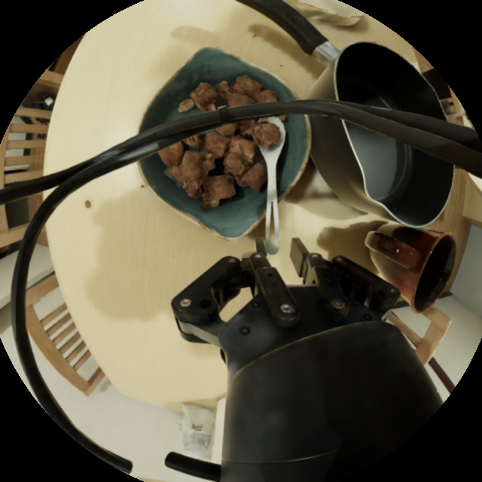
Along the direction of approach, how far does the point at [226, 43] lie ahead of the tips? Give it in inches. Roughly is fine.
Projected onto the approach axis, the distance from the fingertips to the point at [226, 43] comes to 3in.
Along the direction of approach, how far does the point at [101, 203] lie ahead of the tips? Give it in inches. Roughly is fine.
Projected onto the approach axis, the distance from the fingertips to the point at [101, 203] comes to 2in.
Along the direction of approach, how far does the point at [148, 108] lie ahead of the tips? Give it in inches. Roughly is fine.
Projected onto the approach axis, the distance from the fingertips to the point at [148, 108] comes to 1in.
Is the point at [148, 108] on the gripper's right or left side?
In this image, the point at [148, 108] sits on the gripper's left.
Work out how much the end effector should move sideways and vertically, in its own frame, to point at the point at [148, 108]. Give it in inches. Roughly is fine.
The alignment correction needed for the point at [148, 108] in the tool frame is 5in to the left and 6in up.
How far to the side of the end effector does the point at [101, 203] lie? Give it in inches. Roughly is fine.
Measured left/right from the fingertips, the point at [101, 203] sits 9in to the left.
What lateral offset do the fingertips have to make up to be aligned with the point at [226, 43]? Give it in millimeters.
The left/right displacement of the point at [226, 43] relative to the tool tip is 56mm to the left.
